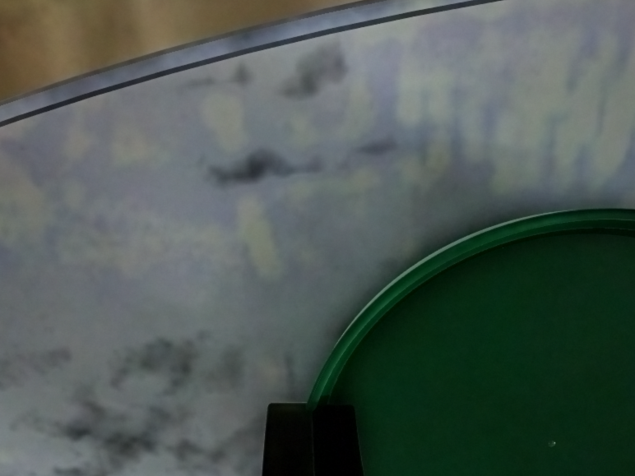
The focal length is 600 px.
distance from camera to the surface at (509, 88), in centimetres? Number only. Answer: 9.7
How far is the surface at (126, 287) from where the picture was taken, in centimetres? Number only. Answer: 10.6
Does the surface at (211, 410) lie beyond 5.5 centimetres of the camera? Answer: yes
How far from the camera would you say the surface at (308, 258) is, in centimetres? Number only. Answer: 10.5
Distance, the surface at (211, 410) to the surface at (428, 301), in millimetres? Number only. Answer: 49
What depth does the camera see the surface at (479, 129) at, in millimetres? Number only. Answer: 99
